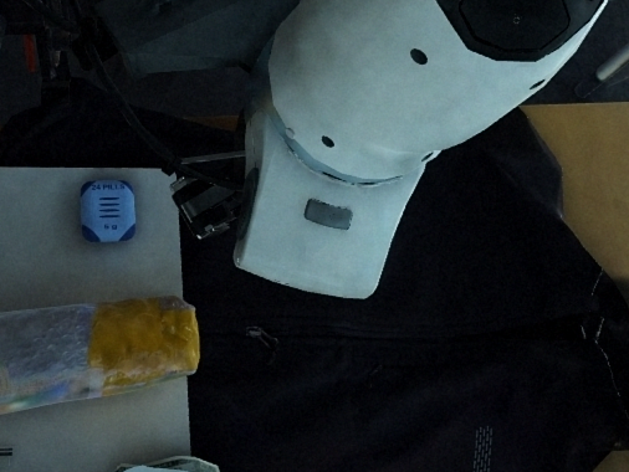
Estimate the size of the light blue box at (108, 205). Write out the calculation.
True size ~ 5.1 cm
Opposite edges: (108, 180), (108, 242)
Size in the image = 242 - 180 = 62 px
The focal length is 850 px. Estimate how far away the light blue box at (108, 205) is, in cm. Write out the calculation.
Depth = focal length * true size / size in the image = 850 * 5.1 / 62 = 69.9 cm
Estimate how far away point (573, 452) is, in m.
0.79
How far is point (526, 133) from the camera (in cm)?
89.5
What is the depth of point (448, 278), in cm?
81.3
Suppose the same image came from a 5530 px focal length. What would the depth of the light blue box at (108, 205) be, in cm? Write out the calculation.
Depth = focal length * true size / size in the image = 5530 * 5.1 / 62 = 454.9 cm
